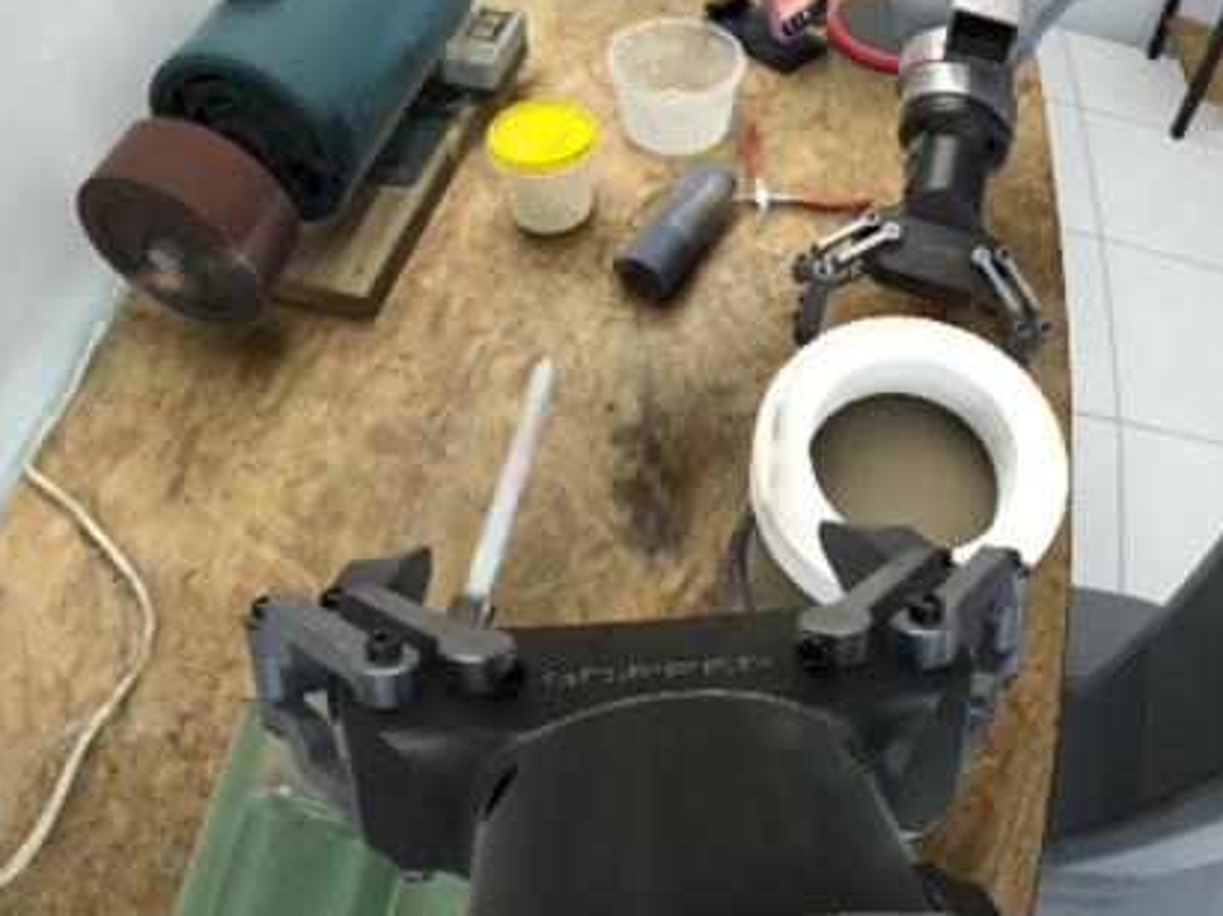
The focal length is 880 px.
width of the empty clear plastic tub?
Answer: It's about 3.7 in across.
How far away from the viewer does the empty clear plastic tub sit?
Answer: Somewhere near 27.5 in.
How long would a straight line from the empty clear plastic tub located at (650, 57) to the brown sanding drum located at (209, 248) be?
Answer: Straight line: 15.6 in.
